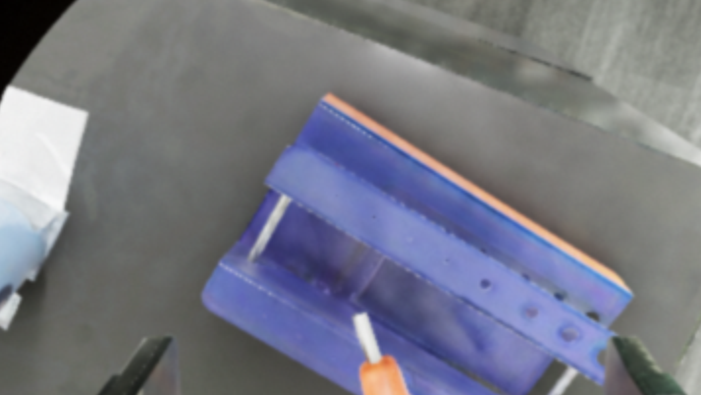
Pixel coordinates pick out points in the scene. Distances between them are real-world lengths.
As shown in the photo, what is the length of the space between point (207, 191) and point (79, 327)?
0.377 ft

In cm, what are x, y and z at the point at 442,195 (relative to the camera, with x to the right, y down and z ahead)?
(4.7, -0.1, 42.5)

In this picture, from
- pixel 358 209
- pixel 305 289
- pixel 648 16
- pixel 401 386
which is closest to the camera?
pixel 401 386

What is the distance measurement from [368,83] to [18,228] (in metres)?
0.20

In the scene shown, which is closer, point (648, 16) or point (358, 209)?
point (358, 209)

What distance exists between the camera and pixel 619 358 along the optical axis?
0.16 m

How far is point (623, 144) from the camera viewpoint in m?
0.45

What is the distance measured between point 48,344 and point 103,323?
37 mm

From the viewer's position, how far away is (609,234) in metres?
0.46

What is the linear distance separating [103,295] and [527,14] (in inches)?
40.89

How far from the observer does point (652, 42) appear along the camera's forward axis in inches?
53.70

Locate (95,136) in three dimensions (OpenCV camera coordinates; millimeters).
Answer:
(-140, -33, 473)

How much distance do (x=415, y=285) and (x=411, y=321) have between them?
0.02 meters

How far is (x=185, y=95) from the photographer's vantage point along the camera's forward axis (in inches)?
18.23

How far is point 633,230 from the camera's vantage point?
1.513ft

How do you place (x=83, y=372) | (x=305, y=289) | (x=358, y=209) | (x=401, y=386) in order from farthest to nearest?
(x=83, y=372), (x=305, y=289), (x=358, y=209), (x=401, y=386)

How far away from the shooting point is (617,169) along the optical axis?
453 mm

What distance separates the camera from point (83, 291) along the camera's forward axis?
19.58 inches

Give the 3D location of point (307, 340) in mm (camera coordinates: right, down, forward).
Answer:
(-21, 69, 405)

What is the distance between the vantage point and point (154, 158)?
0.47 metres

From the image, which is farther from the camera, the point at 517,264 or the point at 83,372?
the point at 83,372

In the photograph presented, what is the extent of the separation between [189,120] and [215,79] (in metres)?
0.03

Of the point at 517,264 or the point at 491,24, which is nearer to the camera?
the point at 517,264
